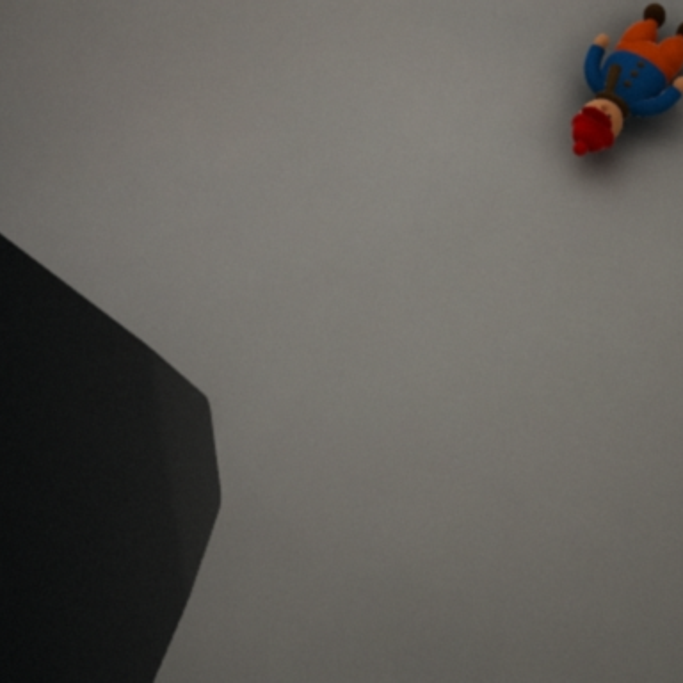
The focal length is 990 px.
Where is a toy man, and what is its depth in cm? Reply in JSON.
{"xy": [625, 84], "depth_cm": 21.7}
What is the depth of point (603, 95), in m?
0.217
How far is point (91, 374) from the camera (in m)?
0.062
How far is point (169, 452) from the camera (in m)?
0.077
